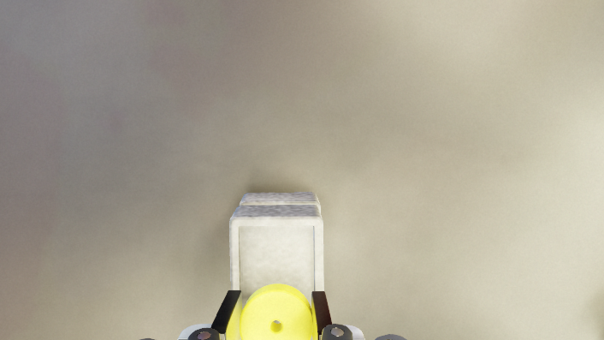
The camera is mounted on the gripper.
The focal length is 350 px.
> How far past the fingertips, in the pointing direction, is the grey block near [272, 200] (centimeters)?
3.8
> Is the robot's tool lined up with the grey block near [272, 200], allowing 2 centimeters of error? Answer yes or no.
No
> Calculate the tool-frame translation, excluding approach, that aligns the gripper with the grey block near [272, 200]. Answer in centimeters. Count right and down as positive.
[-0.3, -4.8]
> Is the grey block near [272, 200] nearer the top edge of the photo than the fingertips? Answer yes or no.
Yes
